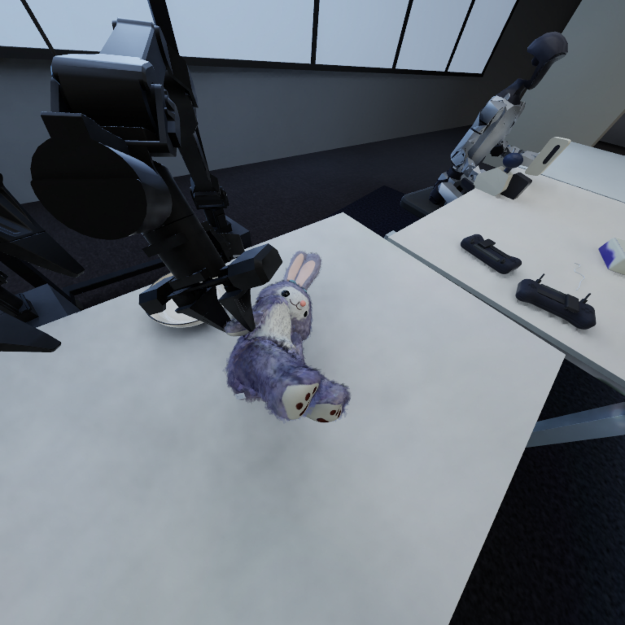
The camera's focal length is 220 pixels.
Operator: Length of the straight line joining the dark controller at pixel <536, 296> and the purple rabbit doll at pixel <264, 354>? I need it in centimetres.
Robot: It's about 75.3 cm.
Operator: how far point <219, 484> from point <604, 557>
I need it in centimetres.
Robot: It's about 158.9 cm.
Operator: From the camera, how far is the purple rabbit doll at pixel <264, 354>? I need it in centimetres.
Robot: I'd say 25.6 cm.
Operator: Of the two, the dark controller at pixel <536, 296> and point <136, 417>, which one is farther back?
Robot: The dark controller at pixel <536, 296> is more distant.
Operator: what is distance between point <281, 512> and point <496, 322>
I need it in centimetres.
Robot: Around 65.0 cm, point to point.
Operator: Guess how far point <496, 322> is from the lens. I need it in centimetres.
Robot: It's roughly 57.6 cm from the lens.
